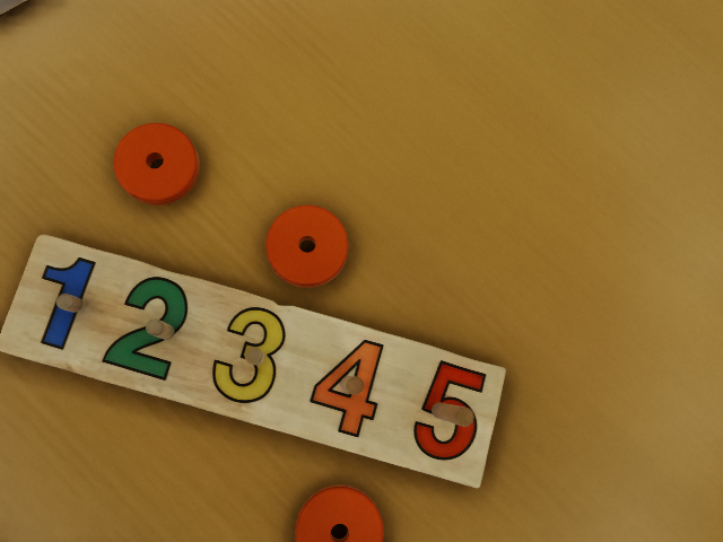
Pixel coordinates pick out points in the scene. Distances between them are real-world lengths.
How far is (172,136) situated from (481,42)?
15.9cm

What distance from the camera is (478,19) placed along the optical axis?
349 mm

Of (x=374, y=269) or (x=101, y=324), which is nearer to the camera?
(x=101, y=324)

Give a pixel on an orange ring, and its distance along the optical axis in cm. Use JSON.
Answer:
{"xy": [165, 176], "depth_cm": 31.2}

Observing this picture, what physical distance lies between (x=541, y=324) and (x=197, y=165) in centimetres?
17.6

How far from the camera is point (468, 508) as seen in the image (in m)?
0.31

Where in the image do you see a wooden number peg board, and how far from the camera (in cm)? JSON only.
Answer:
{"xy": [384, 375], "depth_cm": 30.1}

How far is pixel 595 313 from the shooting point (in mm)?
326

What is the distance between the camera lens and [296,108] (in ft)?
1.09

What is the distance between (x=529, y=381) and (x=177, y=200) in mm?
183

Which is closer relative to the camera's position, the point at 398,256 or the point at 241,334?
the point at 241,334

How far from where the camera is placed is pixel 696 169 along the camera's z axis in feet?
1.12

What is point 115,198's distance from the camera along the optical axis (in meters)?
0.32

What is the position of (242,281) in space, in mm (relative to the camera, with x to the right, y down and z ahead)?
(-55, 5, 317)

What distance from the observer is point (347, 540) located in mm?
290

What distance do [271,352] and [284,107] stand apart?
11.9 centimetres

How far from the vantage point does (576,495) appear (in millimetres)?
310

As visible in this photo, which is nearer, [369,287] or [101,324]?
[101,324]

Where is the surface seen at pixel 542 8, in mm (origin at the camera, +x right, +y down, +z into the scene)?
(93, -134, 352)
